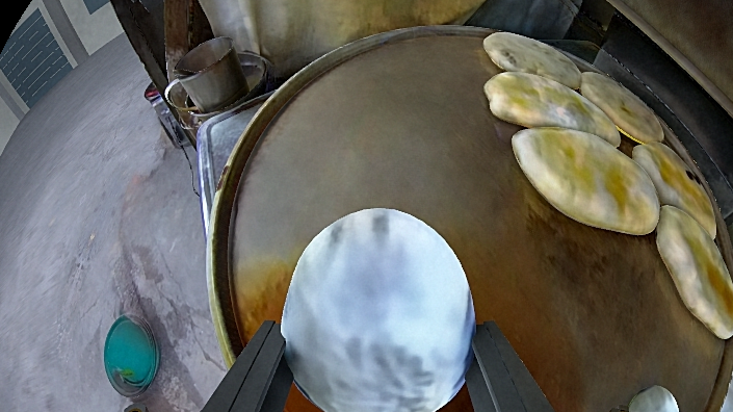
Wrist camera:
Which way is the flatbread at (504,56) from the gripper, left or right?
a: left
b: right
b: right
Which way is the oval flatbread at (588,198) from the gripper, left or right?
a: left
b: right
b: right
Which way is the metal cup at (218,85) from the gripper, left or right?
a: left
b: right
a: left
The oval flatbread at (588,198) - up or down from the gripper's centerline in the wrist image?
a: down
b: up
b: up
